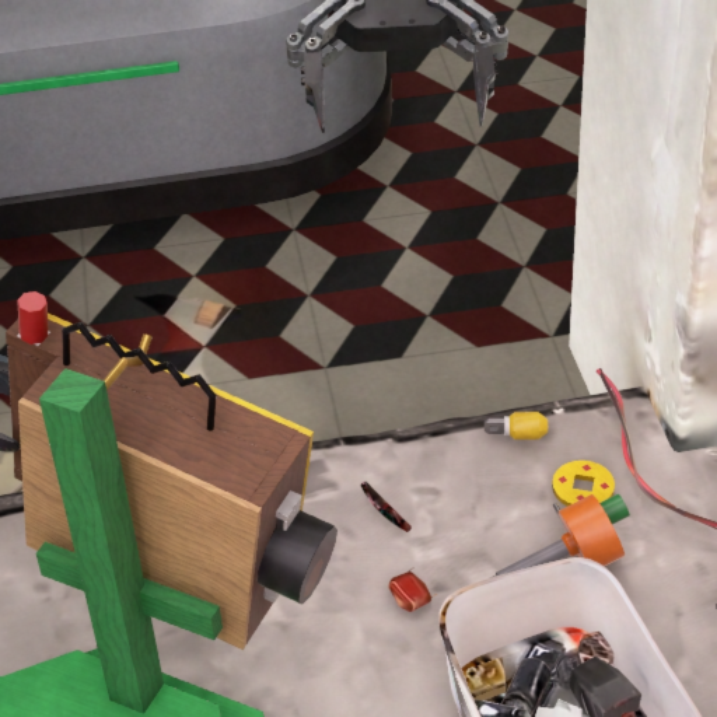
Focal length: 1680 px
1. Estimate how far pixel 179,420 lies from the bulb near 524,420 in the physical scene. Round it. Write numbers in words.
fifteen inches
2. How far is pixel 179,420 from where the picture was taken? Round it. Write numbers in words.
thirty-six inches
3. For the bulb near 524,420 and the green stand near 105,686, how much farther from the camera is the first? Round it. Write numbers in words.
eight inches
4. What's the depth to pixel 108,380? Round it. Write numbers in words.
thirty-four inches
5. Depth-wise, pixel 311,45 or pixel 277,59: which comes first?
pixel 311,45
